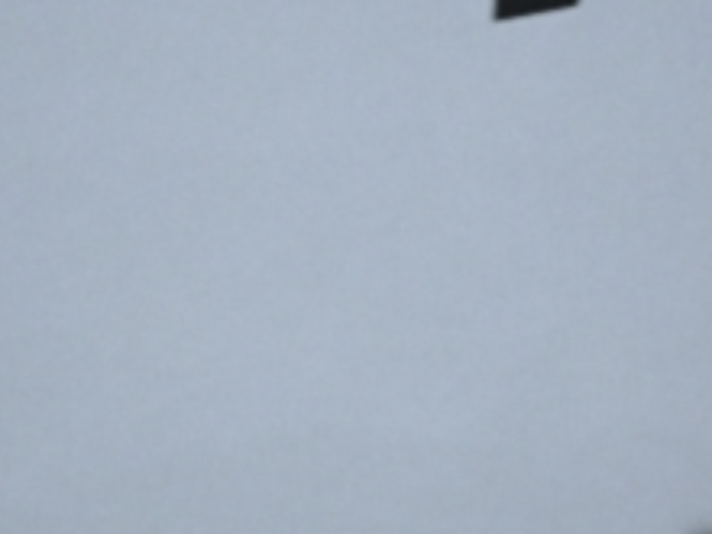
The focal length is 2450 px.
### Along the viewing direction, how far away is the surface at 389,525?
14.9 centimetres

### Tell me the distance between the camera and the surface at 632,179.
12.9 centimetres

### What's the spatial distance between the surface at 318,283 and the surface at 645,279?
2.0 centimetres

### How far away does the surface at 645,279 sit from the point where this was shot?
13.6 centimetres

### Estimate the camera's range to the surface at 318,283.
12.8 centimetres

